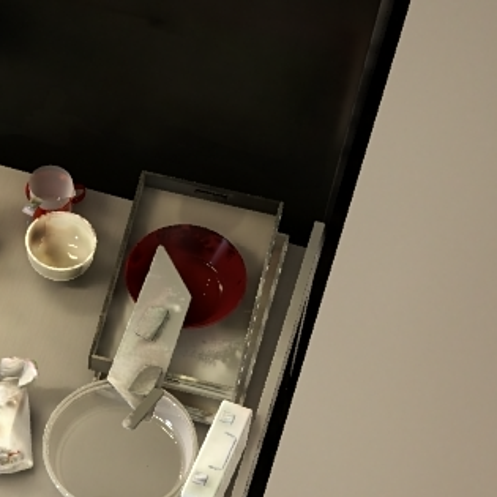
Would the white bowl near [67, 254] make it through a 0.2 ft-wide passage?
No

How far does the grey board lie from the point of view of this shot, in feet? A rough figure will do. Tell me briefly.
Estimated at 12 ft.

